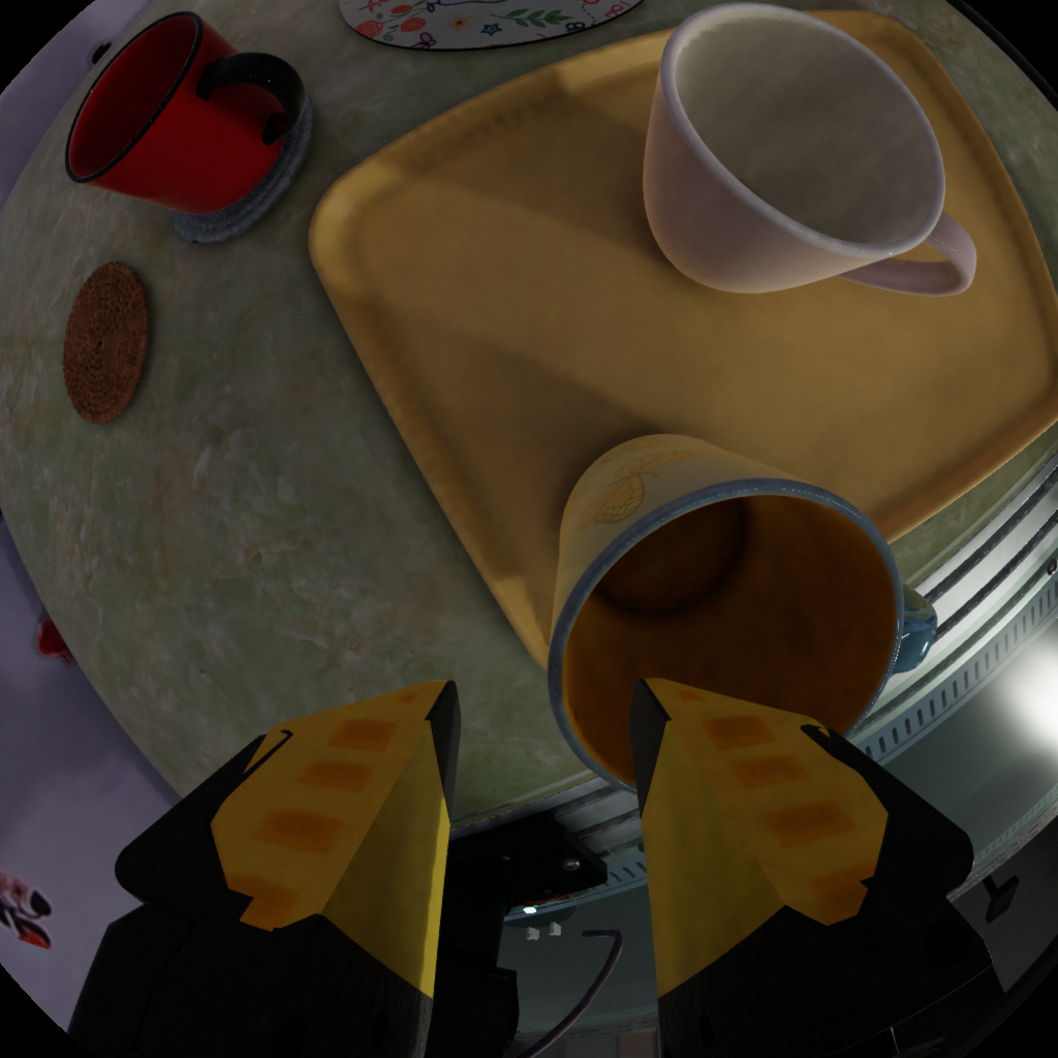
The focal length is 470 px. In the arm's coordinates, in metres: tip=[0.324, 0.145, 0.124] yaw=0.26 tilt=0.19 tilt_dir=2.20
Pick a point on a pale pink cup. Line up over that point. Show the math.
Pale pink cup: at (807, 173)
Spot straight below the gripper: (559, 537)
Offset right in the image ~ 0.096 m
Offset up in the image ~ 0.154 m
Image right, in the arm's axes = (cos(yaw), sin(yaw)) = (cos(0.26), sin(0.26)) = (0.966, 0.257)
Image up, in the arm's axes = (-sin(yaw), cos(yaw)) = (-0.257, 0.966)
Move = offset right * image right + offset up * image up = 0.096 * (0.966, 0.257) + 0.154 * (-0.257, 0.966) = (0.053, 0.173) m
Target = tip + move = (0.324, 0.145) + (0.053, 0.173) = (0.377, 0.318) m
Distance to move = sqrt(0.053**2 + 0.173**2) = 0.181 m
Lined up to begin with (within 0.02 m)? 0.181 >= 0.02, so no
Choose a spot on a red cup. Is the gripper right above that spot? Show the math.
Red cup: at (196, 138)
Spot straight below the gripper: (559, 537)
Offset right in the image ~ -0.142 m
Offset up in the image ~ 0.184 m
Image right, in the arm's axes = (cos(yaw), sin(yaw)) = (cos(0.26), sin(0.26)) = (0.966, 0.257)
Image up, in the arm's axes = (-sin(yaw), cos(yaw)) = (-0.257, 0.966)
Move = offset right * image right + offset up * image up = -0.142 * (0.966, 0.257) + 0.184 * (-0.257, 0.966) = (-0.184, 0.141) m
Target = tip + move = (0.324, 0.145) + (-0.184, 0.141) = (0.140, 0.286) m
Distance to move = sqrt((-0.184)**2 + 0.141**2) = 0.232 m
Lined up (within 0.02 m)? 0.232 >= 0.02, so no
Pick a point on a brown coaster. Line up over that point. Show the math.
Brown coaster: at (91, 332)
Spot straight below the gripper: (559, 537)
Offset right in the image ~ -0.299 m
Offset up in the image ~ 0.134 m
Image right, in the arm's axes = (cos(yaw), sin(yaw)) = (cos(0.26), sin(0.26)) = (0.966, 0.257)
Image up, in the arm's axes = (-sin(yaw), cos(yaw)) = (-0.257, 0.966)
Move = offset right * image right + offset up * image up = -0.299 * (0.966, 0.257) + 0.134 * (-0.257, 0.966) = (-0.323, 0.053) m
Target = tip + move = (0.324, 0.145) + (-0.323, 0.053) = (0.001, 0.198) m
Distance to move = sqrt((-0.323)**2 + 0.053**2) = 0.327 m
Lined up to begin with (within 0.02 m)? 0.327 >= 0.02, so no
